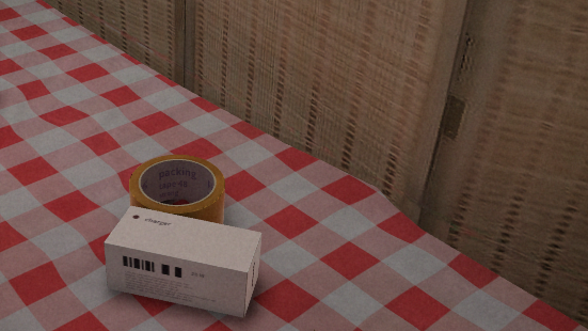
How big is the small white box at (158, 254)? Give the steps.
True size ≈ 15.2 cm
Edge pixels: (103, 243), (258, 276)
Apparent size = √((258 - 103)² + (276 - 243)²) = 158 px
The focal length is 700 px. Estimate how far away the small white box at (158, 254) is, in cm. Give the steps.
Depth = focal length · true size / apparent size = 700 · 15.2 / 158 = 67.3 cm
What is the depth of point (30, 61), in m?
1.050
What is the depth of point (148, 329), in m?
0.665
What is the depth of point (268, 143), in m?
0.934
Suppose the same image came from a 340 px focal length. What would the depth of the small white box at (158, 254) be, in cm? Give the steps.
Depth = focal length · true size / apparent size = 340 · 15.2 / 158 = 32.7 cm
